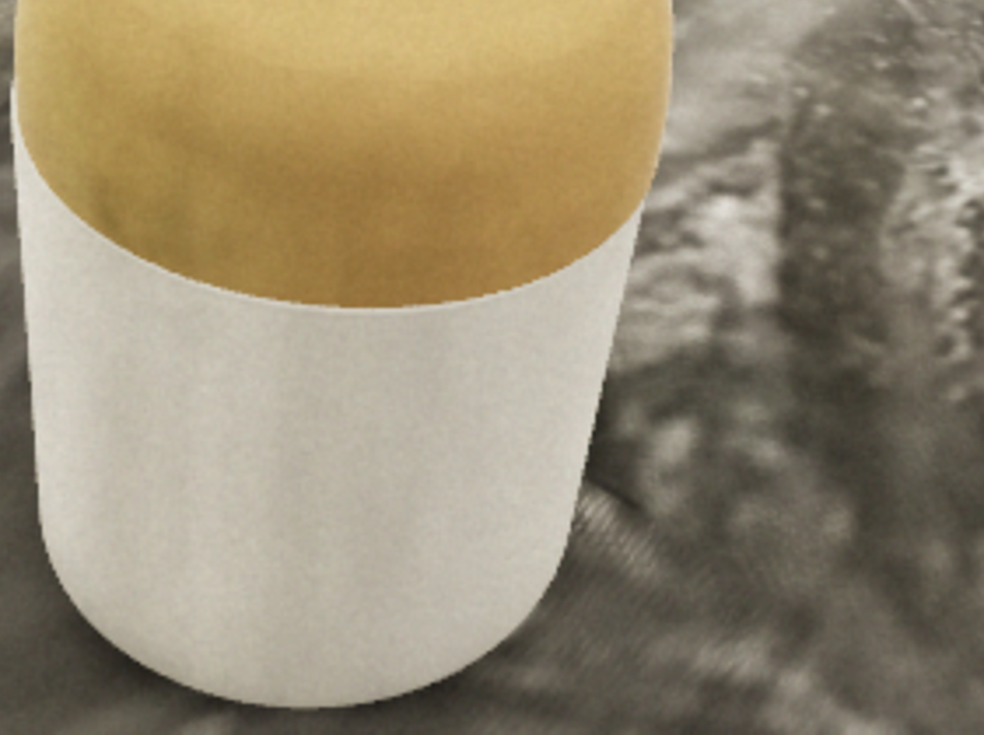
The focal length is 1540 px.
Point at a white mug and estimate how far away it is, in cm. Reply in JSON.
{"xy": [271, 337], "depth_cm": 18.4}
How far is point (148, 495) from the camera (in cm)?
20.7
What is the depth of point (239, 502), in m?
0.203
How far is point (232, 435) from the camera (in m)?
0.195
